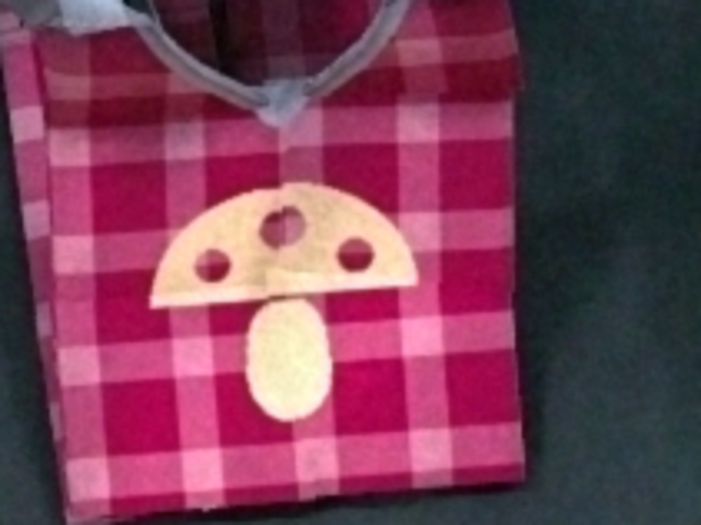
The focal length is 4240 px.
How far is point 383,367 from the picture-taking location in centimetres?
149.3

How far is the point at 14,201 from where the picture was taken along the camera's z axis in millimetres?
1543

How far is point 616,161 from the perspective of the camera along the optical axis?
1.566m

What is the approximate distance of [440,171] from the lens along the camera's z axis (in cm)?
148.2

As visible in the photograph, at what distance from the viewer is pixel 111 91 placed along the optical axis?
143.6cm

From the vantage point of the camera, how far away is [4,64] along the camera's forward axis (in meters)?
1.559

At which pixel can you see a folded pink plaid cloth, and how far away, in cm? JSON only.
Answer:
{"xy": [210, 260], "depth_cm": 148.7}

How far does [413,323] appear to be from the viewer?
1.495 metres

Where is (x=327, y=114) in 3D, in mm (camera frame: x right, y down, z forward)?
(-8, -51, 1473)

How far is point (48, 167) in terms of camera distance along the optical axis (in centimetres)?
147.1

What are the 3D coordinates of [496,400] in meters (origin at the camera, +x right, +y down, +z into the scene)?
(0.051, 0.049, 1.498)
